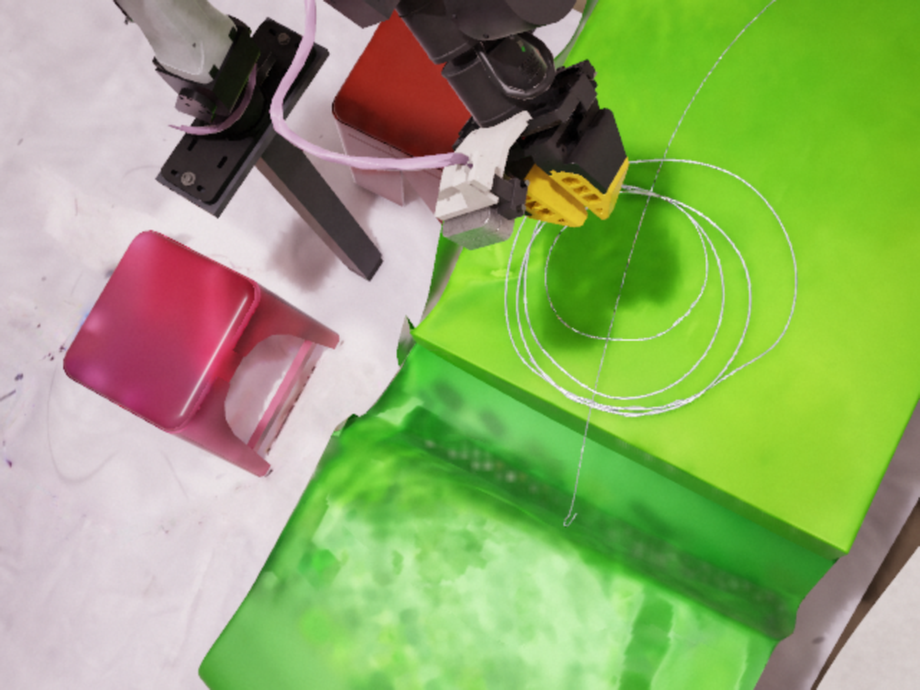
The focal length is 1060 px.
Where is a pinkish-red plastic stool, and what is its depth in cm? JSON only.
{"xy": [181, 332], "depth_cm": 134.4}
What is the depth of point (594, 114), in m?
0.696
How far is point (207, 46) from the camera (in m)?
0.918
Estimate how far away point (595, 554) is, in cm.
94.9
